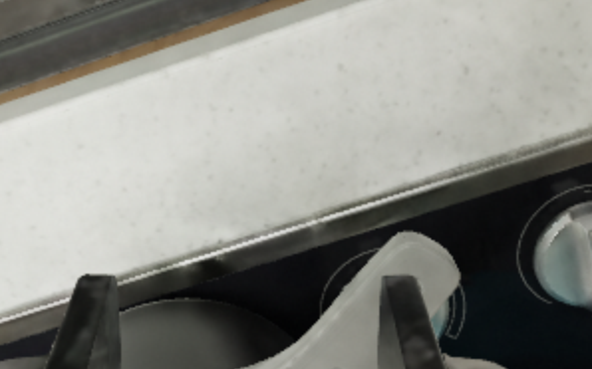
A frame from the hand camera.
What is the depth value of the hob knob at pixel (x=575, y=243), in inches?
13.6 inches
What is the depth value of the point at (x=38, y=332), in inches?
14.2 inches
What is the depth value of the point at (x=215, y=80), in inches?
13.0 inches
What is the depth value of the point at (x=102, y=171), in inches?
13.4 inches
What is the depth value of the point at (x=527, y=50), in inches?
13.1 inches
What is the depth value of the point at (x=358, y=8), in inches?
12.8 inches
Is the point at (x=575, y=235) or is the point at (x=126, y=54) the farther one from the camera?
the point at (x=126, y=54)
